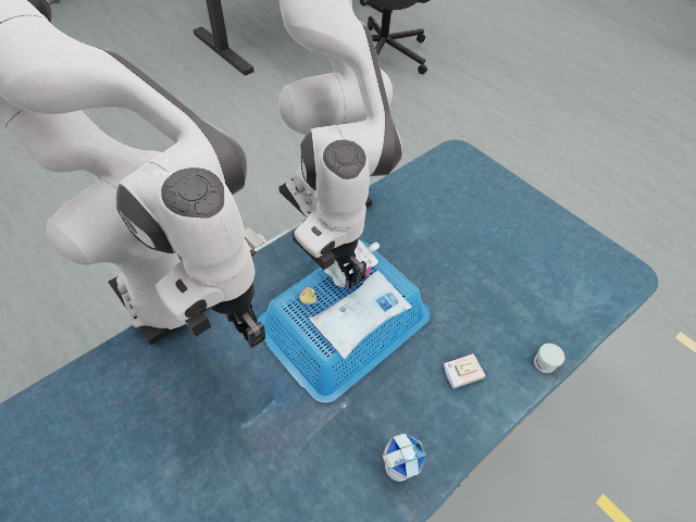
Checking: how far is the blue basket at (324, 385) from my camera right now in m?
Roughly 0.994 meters from the viewpoint.
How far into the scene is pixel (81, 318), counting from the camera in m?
About 1.935 meters.
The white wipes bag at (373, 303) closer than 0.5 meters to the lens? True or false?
false
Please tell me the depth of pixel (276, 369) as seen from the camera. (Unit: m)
Depth: 1.053 meters.
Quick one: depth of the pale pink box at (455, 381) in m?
About 1.028 meters.
